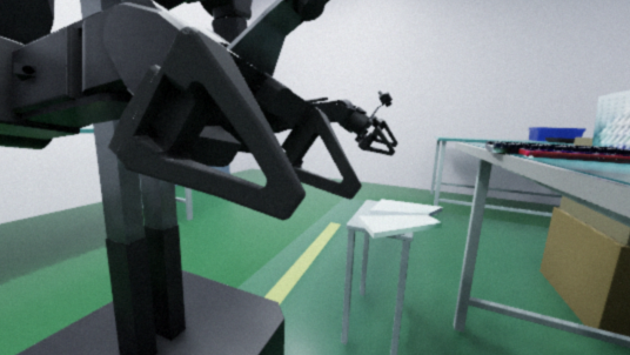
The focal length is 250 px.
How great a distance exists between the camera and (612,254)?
1083 mm

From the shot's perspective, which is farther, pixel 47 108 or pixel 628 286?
pixel 628 286

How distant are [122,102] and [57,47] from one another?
0.080m

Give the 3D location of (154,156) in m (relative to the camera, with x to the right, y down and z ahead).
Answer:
(-0.068, -0.009, 0.105)

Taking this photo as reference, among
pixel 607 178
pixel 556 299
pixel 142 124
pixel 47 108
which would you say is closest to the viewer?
pixel 142 124

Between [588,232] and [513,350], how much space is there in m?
0.727

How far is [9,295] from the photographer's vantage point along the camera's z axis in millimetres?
1265

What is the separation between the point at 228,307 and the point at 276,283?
1.842 feet

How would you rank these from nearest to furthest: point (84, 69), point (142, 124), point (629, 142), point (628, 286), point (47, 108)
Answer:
point (142, 124) < point (84, 69) < point (47, 108) < point (629, 142) < point (628, 286)

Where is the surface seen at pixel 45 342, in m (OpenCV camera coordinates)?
(-0.786, 0.479, 0.734)

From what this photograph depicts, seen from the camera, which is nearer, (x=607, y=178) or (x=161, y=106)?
(x=161, y=106)

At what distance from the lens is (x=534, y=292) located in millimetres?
1452

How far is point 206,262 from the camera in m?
1.624

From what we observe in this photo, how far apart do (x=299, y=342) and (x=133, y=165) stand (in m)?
1.178

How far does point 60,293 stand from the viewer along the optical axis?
1.295 metres

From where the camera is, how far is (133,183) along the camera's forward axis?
600 millimetres

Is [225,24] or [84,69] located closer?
[84,69]

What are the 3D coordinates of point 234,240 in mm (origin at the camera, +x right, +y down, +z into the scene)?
(-633, 486, 1947)

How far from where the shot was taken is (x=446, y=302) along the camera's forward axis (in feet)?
4.379

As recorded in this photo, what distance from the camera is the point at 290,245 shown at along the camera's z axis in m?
1.906

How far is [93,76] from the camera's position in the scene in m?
0.194

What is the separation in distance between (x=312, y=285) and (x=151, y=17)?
4.831 feet

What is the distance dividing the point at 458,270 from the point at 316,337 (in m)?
1.089
